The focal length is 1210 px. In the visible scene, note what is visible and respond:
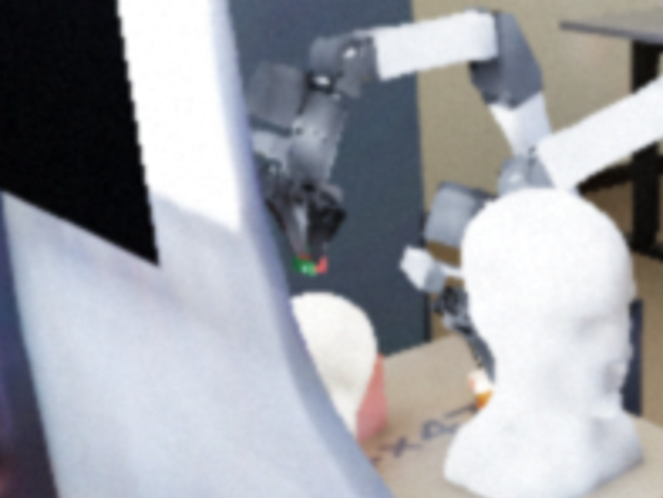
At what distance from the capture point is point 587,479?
4.151 ft

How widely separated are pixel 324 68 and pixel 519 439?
558 millimetres

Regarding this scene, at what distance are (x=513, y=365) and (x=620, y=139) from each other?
0.309 meters

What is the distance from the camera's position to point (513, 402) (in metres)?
1.270

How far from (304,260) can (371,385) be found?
9.01 inches

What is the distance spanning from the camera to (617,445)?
1297mm

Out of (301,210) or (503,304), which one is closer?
(503,304)

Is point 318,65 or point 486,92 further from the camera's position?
point 486,92

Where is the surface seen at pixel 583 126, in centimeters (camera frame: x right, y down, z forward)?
(28.7, -14.4, 137.8)

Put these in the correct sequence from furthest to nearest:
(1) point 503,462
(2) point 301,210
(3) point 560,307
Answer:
(2) point 301,210 > (1) point 503,462 > (3) point 560,307

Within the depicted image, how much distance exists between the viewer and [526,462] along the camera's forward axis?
1239mm

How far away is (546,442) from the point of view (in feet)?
4.109

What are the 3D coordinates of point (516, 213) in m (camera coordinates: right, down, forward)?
(0.183, -0.037, 1.211)

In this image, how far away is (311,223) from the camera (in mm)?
1576

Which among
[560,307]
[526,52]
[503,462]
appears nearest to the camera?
[560,307]

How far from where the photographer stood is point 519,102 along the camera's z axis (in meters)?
1.673

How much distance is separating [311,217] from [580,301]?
493mm

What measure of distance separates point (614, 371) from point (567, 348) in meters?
0.058

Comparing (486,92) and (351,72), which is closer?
(351,72)

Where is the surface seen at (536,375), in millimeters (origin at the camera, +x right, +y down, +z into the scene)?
(208, 128, 1227)

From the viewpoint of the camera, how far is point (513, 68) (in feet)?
5.385

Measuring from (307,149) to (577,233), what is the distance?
475 mm

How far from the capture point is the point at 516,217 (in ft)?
3.962
